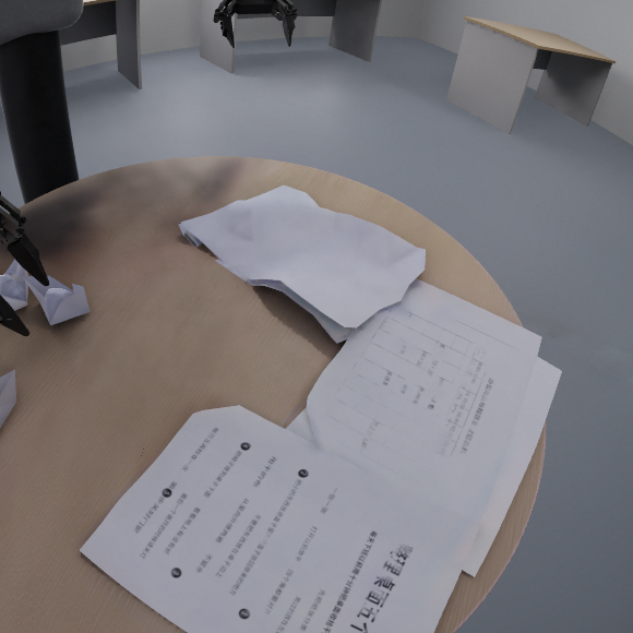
In this image, is the white printed sheet at [433, 409] narrower than 0.45 meters?
Options: No | Yes
-> Yes
Tell me the distance between the camera and the white sheet at [532, 428].
Options: 0.25 meters | 0.13 meters | 0.48 meters | 0.95 meters
-> 0.48 meters
Which is at a greater distance from the camera, the white printed sheet at [433, 409] or the creased sheet at [348, 290]?
Options: the white printed sheet | the creased sheet
-> the creased sheet
